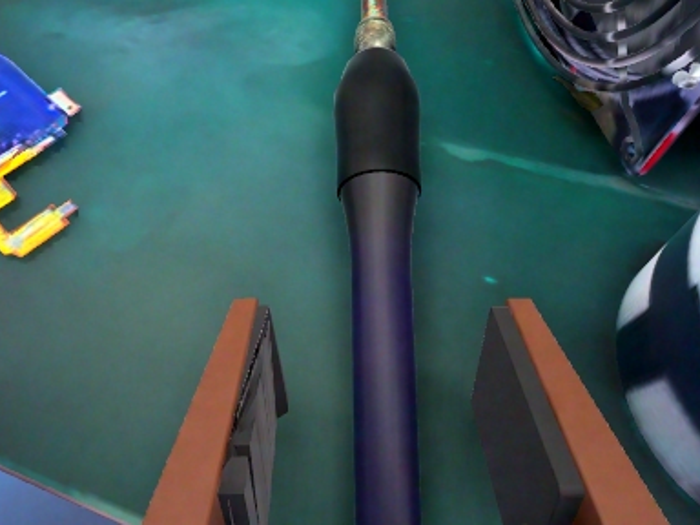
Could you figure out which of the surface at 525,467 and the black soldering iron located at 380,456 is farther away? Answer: black soldering iron located at 380,456
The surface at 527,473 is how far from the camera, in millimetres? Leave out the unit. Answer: 72
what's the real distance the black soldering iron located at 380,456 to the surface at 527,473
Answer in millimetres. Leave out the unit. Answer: 33
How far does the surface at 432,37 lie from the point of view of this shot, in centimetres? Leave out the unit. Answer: 17.5
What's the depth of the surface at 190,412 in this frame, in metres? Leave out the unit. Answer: 0.069
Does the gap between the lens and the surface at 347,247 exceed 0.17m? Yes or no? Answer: no
